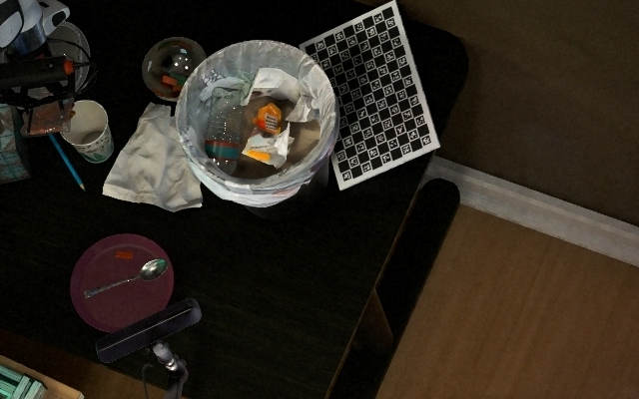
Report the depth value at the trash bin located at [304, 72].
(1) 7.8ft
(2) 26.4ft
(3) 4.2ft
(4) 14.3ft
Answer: 4
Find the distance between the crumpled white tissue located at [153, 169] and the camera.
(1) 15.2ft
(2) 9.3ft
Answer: 1
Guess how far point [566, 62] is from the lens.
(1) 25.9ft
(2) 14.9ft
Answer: 2
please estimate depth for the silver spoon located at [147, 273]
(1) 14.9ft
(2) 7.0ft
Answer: 1
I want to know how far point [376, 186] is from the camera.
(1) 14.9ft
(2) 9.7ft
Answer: 1
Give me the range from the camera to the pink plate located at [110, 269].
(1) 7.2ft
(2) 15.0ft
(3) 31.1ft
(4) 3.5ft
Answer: 2
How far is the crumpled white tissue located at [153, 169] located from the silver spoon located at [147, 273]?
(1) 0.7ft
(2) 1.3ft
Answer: 1
